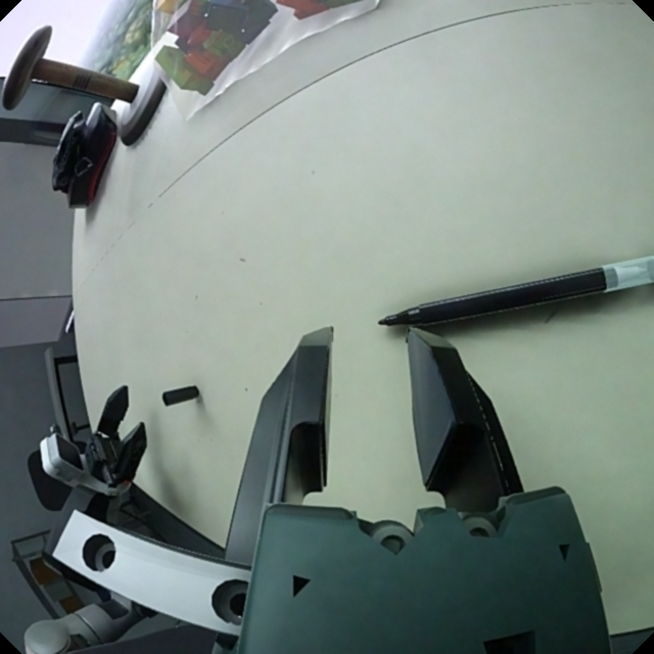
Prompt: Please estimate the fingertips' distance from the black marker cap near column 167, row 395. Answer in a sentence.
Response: The gap between the jaw tips and the black marker cap near column 167, row 395 is about 19.5 centimeters.

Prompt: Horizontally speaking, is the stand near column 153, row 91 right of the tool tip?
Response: nope

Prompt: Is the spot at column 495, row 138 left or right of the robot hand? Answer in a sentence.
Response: The spot at column 495, row 138 is positioned to the gripper's right.

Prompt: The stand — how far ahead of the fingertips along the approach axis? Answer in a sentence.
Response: Counting only the direction the gripper points, the stand is ahead of the jaw tips by 30.0 centimeters.

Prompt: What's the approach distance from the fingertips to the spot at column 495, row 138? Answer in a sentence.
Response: The fingertips would draw level with the spot at column 495, row 138 after a forward move of 5.7 centimeters.

